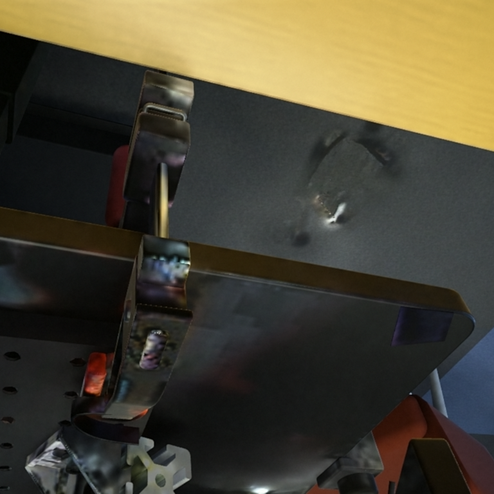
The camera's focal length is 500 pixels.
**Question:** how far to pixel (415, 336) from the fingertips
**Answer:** Pixel (415, 336) is located 155mm from the end effector's fingertips.

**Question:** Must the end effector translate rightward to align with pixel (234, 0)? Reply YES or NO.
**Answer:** YES

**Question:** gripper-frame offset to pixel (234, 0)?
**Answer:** In the tool frame, the offset from the fingertips to pixel (234, 0) is 10mm right, 81mm up and 157mm forward.

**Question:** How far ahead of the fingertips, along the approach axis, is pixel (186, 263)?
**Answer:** Measured along the approach axis, the fingertips are short of pixel (186, 263) by 44mm.

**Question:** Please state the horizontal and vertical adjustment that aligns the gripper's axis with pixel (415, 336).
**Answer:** The sideways and vertical offset from the gripper's axis to pixel (415, 336) is 97mm right and 61mm down.

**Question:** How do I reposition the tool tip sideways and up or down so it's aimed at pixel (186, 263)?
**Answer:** To point right at pixel (186, 263), I need to shift 5mm left and 17mm up.

